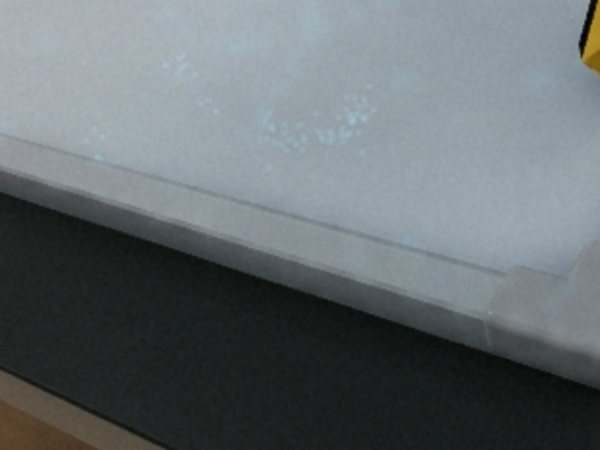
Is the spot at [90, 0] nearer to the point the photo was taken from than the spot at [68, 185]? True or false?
False.
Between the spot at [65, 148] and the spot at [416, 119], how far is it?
~120 millimetres
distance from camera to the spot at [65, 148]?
Close to 323 millimetres.
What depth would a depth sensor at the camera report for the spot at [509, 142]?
It's about 267 millimetres away.
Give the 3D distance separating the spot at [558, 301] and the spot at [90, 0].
Estimated: 267 millimetres.
